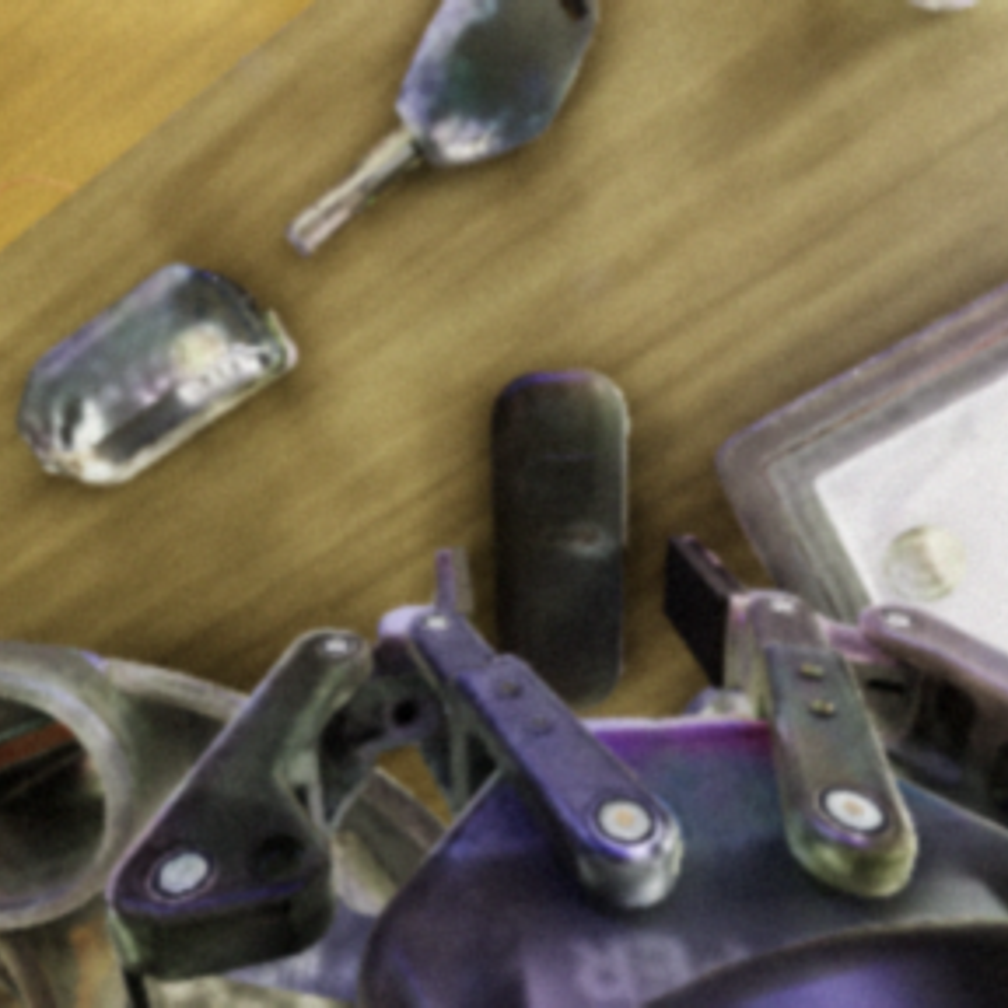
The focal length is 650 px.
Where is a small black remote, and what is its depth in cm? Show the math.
Pixel: (558, 509)
Edge pixels: (490, 539), (625, 539)
Size in the image = 625 - 490 = 135 px
True size: about 3.5 cm
Distance = focal length * true size / size in the image = 650 * 3.5 / 135 = 16.9 cm
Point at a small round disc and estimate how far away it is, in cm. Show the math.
Pixel: (936, 551)
Edge pixels: (882, 563), (966, 563)
Size in the image = 966 - 882 = 84 px
True size: about 2.1 cm
Distance = focal length * true size / size in the image = 650 * 2.1 / 84 = 16.2 cm
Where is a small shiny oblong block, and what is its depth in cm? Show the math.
Pixel: (194, 337)
Edge pixels: (31, 450), (256, 297)
Size in the image = sqrt((256 - 31)^2 + (450 - 297)^2) = 272 px
True size: about 7.0 cm
Distance = focal length * true size / size in the image = 650 * 7.0 / 272 = 16.7 cm
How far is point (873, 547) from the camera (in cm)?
17.4
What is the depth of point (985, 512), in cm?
17.2
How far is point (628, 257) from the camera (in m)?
0.17
